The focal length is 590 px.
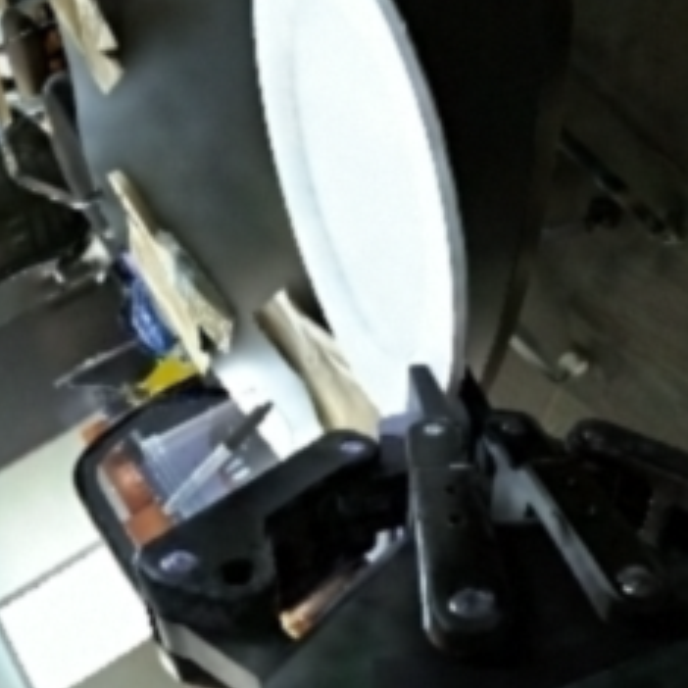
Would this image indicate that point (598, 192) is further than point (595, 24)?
Yes

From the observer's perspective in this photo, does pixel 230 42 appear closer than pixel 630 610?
No

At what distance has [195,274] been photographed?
0.471m

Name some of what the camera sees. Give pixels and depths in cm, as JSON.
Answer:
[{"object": "white plate", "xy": [360, 57], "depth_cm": 15.7}]

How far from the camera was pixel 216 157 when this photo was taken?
0.348m

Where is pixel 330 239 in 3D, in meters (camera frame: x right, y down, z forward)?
(-0.006, -0.048, 0.267)

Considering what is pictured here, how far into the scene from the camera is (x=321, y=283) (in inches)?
11.03

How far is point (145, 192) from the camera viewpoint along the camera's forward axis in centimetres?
49.4

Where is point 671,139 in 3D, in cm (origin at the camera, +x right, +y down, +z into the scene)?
(50.4, -30.3, 77.0)

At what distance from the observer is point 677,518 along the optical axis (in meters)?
0.114

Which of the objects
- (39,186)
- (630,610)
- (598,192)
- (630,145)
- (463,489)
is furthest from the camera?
(598,192)

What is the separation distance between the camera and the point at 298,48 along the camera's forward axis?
216mm

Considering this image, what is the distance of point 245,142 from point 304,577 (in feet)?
0.843

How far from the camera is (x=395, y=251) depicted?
0.610ft

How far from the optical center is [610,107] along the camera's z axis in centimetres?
82.4

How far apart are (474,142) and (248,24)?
137mm

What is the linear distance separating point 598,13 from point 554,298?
0.572m

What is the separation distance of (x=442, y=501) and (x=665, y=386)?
1.101 m
